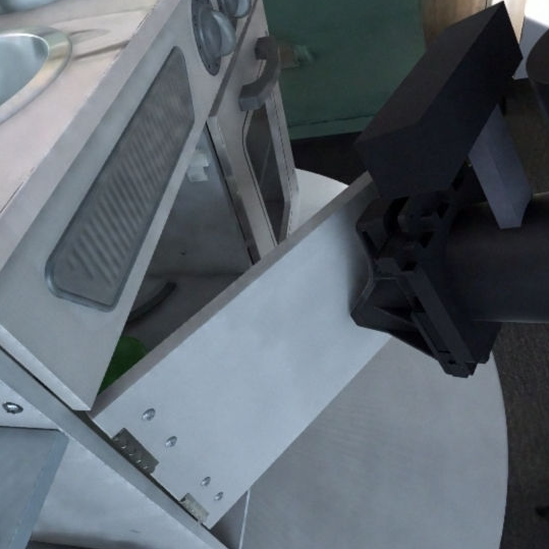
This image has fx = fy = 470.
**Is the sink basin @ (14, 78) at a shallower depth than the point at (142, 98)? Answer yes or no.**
No

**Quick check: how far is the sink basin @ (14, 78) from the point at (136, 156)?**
The straight-line distance between the sink basin @ (14, 78) and the point at (136, 156) is 12.5 centimetres.

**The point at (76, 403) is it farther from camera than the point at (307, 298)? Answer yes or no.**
No

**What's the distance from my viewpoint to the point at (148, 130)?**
The range from the camera to the point at (148, 130) is 25.3 centimetres.

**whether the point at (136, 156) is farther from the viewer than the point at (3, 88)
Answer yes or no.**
No

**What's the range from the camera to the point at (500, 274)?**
The camera sees the point at (500, 274) at a depth of 19.7 centimetres.

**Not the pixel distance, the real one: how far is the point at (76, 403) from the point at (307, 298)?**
The distance of the point at (76, 403) from the point at (307, 298) is about 14.0 centimetres.

